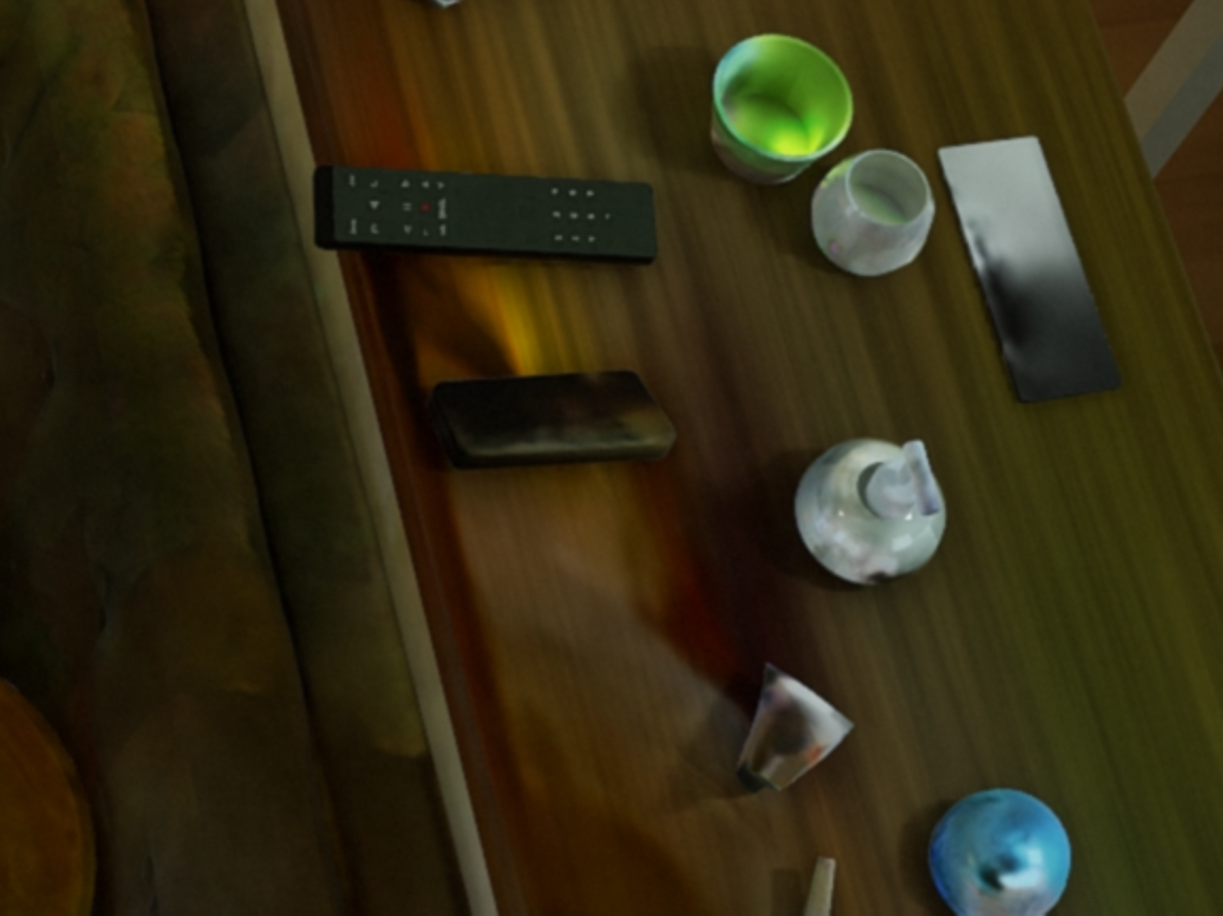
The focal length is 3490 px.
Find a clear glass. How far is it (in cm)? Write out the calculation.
Location: (855, 208)
Edges: (873, 151), (873, 275)
Size in the image = 275 − 151 = 124 px
Actual size ≈ 6.7 cm
Depth = focal length × actual size ÷ size in the image = 3490 × 6.7 ÷ 124 = 188.6 cm
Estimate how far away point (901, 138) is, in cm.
188.6
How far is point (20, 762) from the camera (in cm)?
214.0
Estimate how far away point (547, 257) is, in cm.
179.2
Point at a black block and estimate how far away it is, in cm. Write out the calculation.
Location: (592, 433)
Edges: (434, 426), (663, 413)
Size in the image = √((663 − 434)² + (426 − 413)²) = 229 px
Actual size ≈ 11.5 cm
Depth = focal length × actual size ÷ size in the image = 3490 × 11.5 ÷ 229 = 175.3 cm
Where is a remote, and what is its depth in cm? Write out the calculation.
Location: (605, 232)
Edges: (313, 207), (654, 224)
Size in the image = √((654 − 313)² + (224 − 207)²) = 341 px
Actual size ≈ 17.8 cm
Depth = focal length × actual size ÷ size in the image = 3490 × 17.8 ÷ 341 = 182.2 cm
